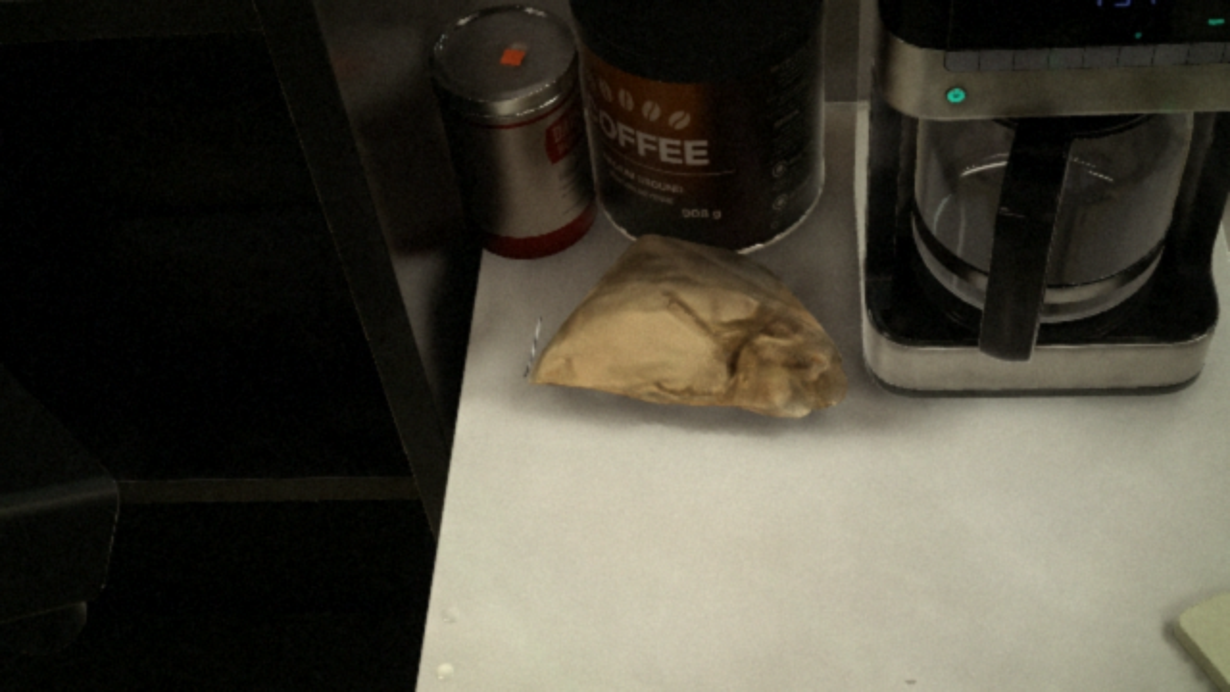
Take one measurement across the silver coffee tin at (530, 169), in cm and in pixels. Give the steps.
Physical size ≈ 8.8 cm
Edges: (457, 182), (591, 160)
Size in the image = sqrt((591 - 457)^2 + (182 - 160)^2) = 136 px
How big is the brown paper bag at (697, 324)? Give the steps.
Physical size ≈ 15.5 cm
Edges: (576, 306), (835, 346)
Size in the image = sqrt((835 - 576)^2 + (346 - 306)^2) = 262 px
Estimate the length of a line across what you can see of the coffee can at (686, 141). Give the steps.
Physical size ≈ 14.9 cm
Edges: (592, 149), (824, 131)
Size in the image = sqrt((824 - 592)^2 + (149 - 131)^2) = 233 px
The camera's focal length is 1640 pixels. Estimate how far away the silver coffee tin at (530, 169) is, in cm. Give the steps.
Distance = focal length * physical size / size in the image = 1640 * 8.8 / 136 = 106.1 cm
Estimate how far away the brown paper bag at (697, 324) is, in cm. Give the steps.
Distance = focal length * physical size / size in the image = 1640 * 15.5 / 262 = 97.0 cm
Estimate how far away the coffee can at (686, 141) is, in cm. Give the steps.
Distance = focal length * physical size / size in the image = 1640 * 14.9 / 233 = 104.9 cm
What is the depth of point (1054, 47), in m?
0.772
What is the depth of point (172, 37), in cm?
119.4
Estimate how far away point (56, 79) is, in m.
1.232
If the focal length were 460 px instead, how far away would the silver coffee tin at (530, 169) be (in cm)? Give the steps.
Distance = focal length * physical size / size in the image = 460 * 8.8 / 136 = 29.8 cm
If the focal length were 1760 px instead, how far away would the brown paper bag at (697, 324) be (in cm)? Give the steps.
Distance = focal length * physical size / size in the image = 1760 * 15.5 / 262 = 104.1 cm
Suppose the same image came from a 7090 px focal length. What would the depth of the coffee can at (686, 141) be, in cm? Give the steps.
Distance = focal length * physical size / size in the image = 7090 * 14.9 / 233 = 453.4 cm
